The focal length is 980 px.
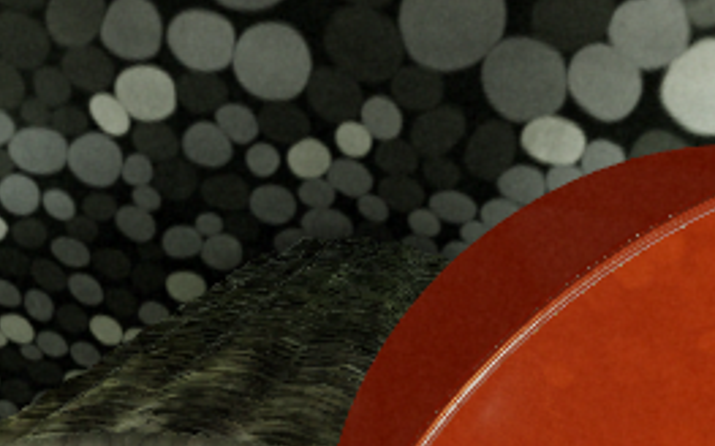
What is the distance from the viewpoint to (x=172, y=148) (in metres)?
0.475

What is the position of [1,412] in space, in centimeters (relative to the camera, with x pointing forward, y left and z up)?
(58.0, 20.9, -11.2)

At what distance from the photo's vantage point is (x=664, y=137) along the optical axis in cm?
41.6

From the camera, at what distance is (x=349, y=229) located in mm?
498

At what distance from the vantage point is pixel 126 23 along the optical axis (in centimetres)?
44.5

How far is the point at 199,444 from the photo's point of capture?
0.228 m

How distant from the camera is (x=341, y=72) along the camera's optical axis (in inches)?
17.46

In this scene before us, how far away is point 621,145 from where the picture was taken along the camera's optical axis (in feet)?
1.393

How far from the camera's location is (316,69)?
44.5cm

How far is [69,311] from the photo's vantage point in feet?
1.755

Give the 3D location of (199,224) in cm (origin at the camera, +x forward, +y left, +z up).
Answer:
(49.8, 7.8, -0.2)

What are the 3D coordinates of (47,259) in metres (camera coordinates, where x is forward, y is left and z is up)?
(0.517, 0.160, -0.020)
